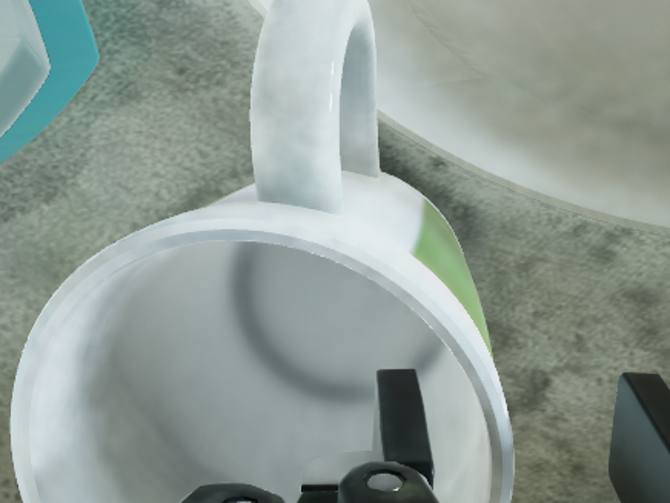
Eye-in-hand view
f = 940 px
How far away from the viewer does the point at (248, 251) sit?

26.8 centimeters

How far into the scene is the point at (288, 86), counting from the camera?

16.2 centimeters

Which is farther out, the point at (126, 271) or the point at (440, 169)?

the point at (440, 169)

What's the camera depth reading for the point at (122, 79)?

26.8 centimeters

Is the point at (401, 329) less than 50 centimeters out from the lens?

yes

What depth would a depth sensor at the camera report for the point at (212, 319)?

25.5 centimeters

